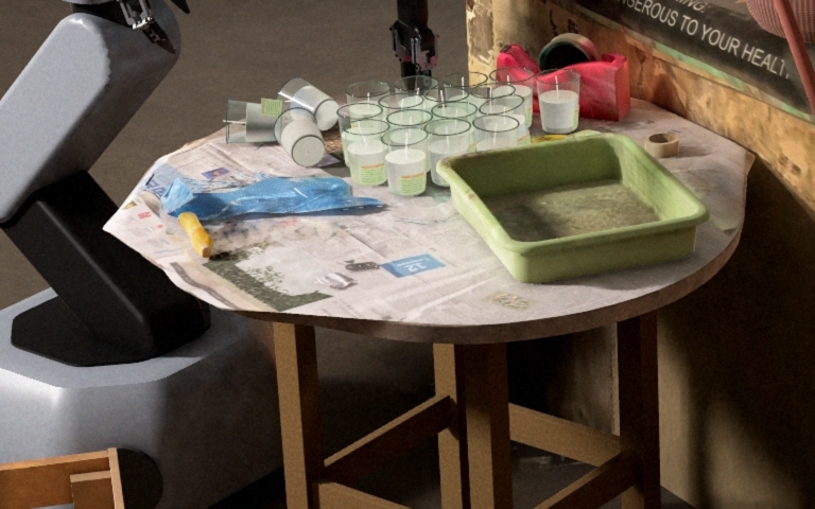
For a 0.1 feet opening, is the glass candle @ <305, 152> narrow enough? Write 1 for yes and 0 for no. Answer: 0
For a 0.1 feet opening, is the labelled glass candle @ <559, 106> narrow enough? Write 1 for yes and 0 for no. Answer: 0
What's the real length of the labelled glass candle @ <559, 106>, longest dimension? Answer: 0.3 feet.
Tell me how far into the scene the green plastic container sits, measured from the camera. Answer: 14.1 feet.
